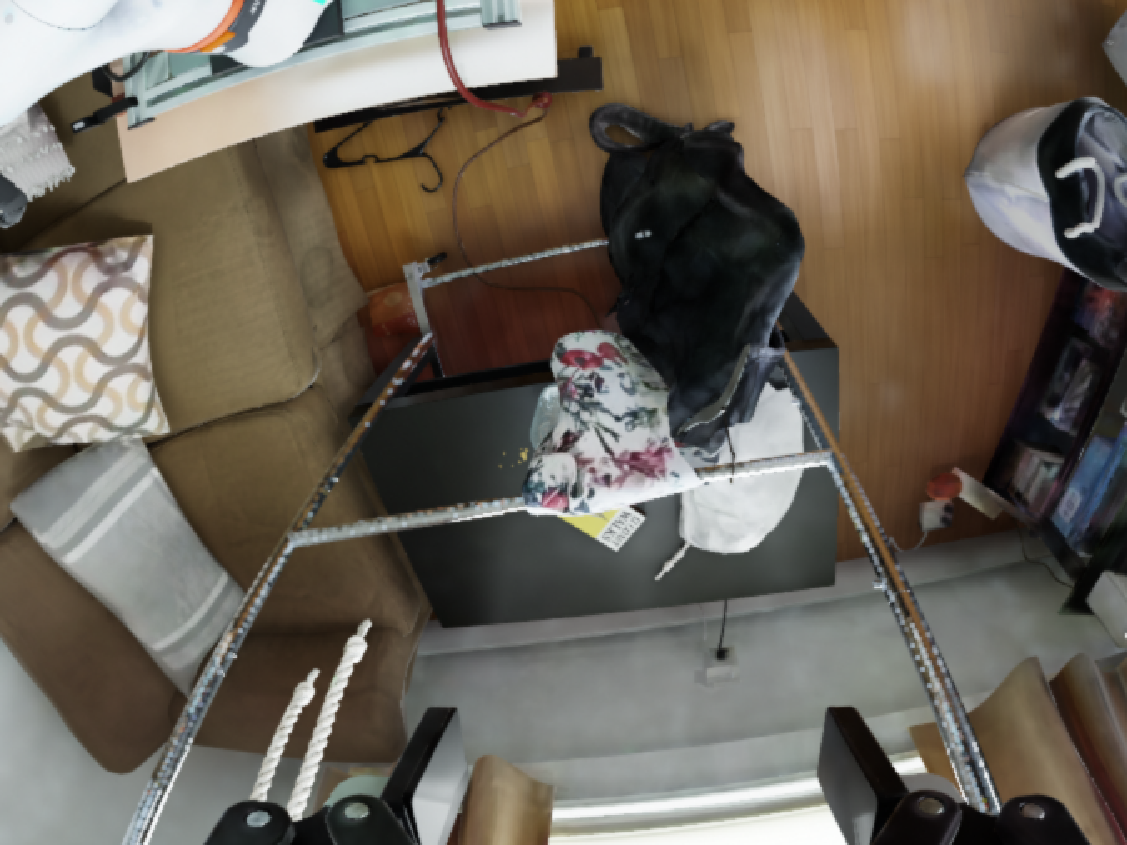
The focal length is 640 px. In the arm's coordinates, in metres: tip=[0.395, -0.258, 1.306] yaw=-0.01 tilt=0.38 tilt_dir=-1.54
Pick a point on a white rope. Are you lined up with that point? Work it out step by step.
White rope: pixel (300, 795)
Where the gripper would land: (631, 175)
Error right in the picture ≈ -0.228 m
Error up in the picture ≈ -0.234 m
Picture right, in the arm's axes = (cos(yaw), sin(yaw)) = (cos(-0.01), sin(-0.01)) = (1.000, -0.010)
Picture up, in the arm's axes = (-sin(yaw), cos(yaw)) = (0.010, 1.000)
Move = error right × picture right + error up × picture up = -0.228 × (1.000, -0.010) + (-0.234) × (0.010, 1.000) = (-0.230, -0.232) m
Goal = tip + move = (0.395, -0.258) + (-0.230, -0.232) = (0.165, -0.490) m
Distance to move = √((-0.230)² + (-0.232)²) = 0.327 m
Lined up (within 0.02 m)? 0.327 ≥ 0.02, so no
